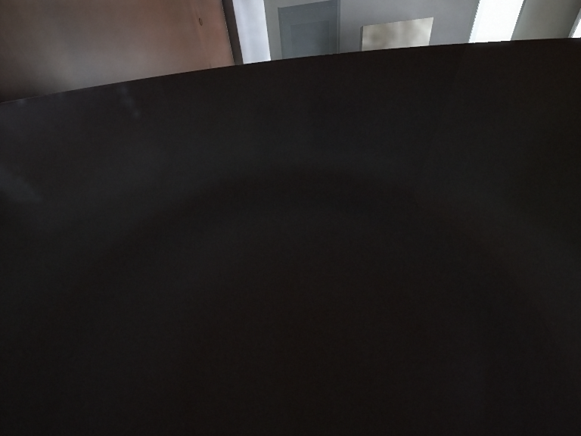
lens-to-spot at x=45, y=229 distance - 3.3 inches.
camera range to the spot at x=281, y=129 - 5.2 inches.
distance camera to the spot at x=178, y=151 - 4.8 inches.
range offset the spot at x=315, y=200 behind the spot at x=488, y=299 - 2.3 inches.
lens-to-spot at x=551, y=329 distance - 2.5 inches.
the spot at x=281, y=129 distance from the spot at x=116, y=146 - 3.0 inches.
